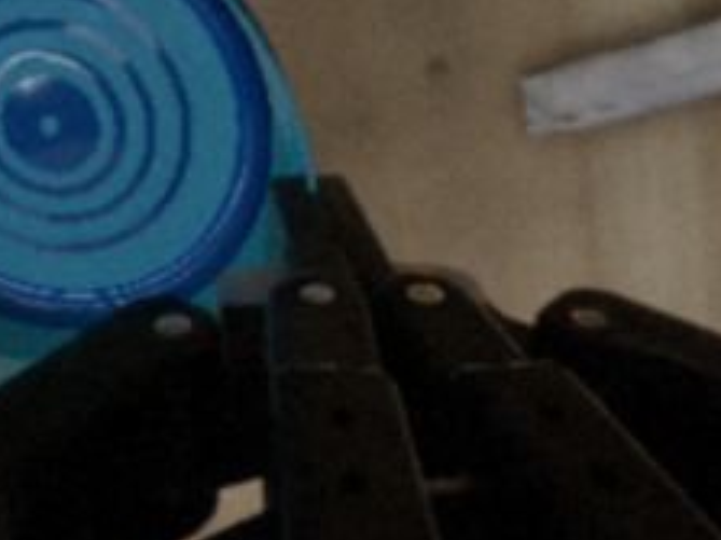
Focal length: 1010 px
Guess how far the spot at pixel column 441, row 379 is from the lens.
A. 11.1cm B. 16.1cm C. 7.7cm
A
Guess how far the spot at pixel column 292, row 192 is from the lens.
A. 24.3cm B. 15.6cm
B
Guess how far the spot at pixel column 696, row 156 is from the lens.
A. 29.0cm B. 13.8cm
A
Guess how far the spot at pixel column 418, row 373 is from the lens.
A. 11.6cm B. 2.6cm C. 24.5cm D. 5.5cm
A
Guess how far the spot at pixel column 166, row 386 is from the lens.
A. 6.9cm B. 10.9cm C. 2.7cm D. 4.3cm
B
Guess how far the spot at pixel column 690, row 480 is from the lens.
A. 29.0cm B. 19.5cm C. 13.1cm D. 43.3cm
C
